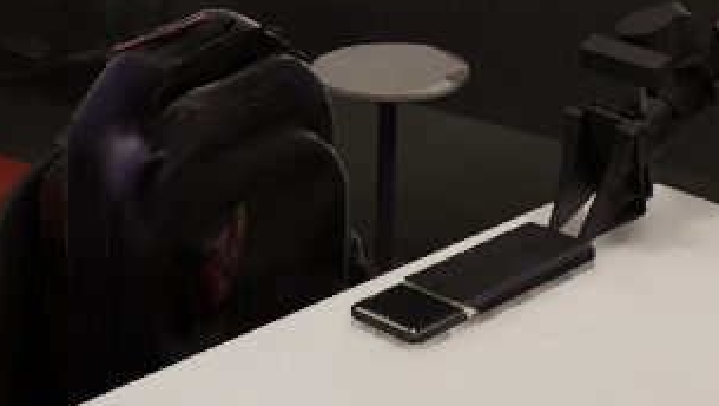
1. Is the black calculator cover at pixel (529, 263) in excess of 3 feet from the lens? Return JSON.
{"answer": true}
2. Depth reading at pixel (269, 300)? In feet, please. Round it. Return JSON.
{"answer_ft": 6}
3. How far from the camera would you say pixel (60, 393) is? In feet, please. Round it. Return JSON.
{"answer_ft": 6}
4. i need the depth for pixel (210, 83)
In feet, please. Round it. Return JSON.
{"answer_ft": 6}
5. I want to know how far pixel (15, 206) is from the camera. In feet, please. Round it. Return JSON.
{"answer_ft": 6}
